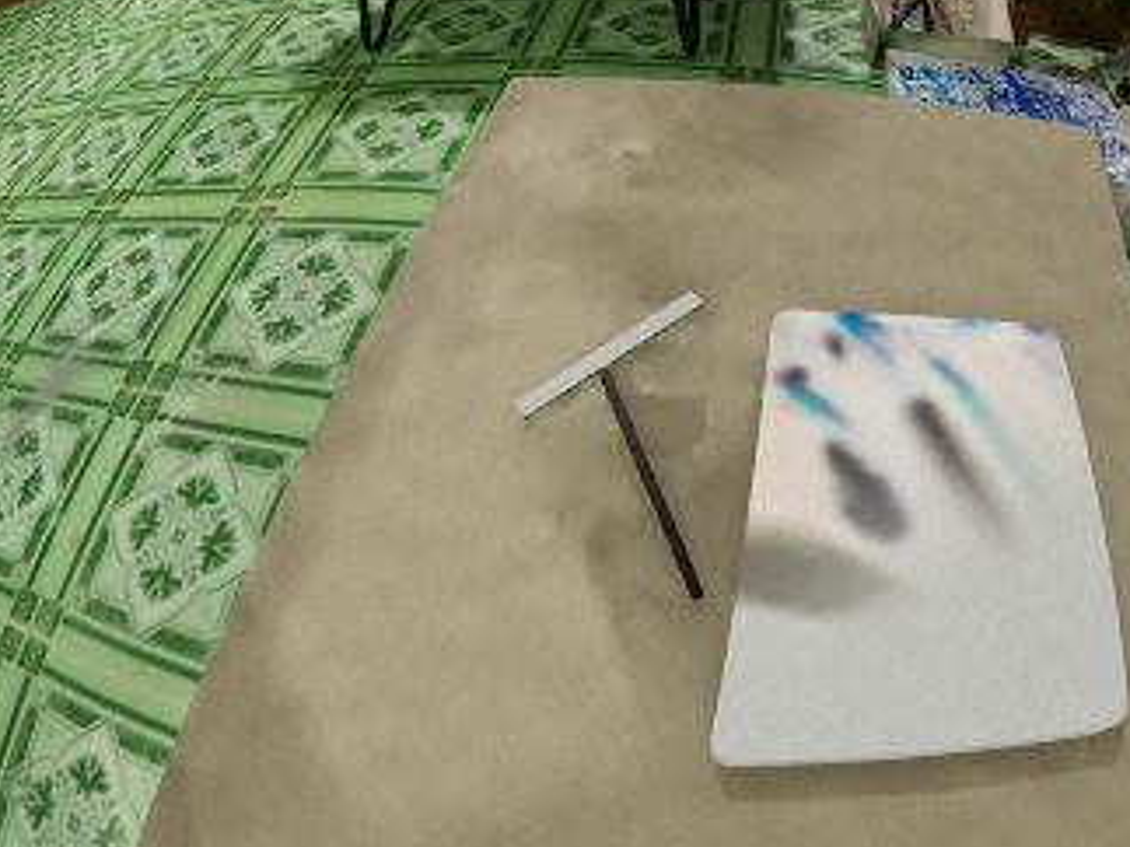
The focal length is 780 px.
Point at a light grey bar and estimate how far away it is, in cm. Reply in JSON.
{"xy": [620, 344], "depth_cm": 47.1}
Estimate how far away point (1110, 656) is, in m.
0.31
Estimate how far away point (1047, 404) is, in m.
0.39
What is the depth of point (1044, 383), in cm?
40.1
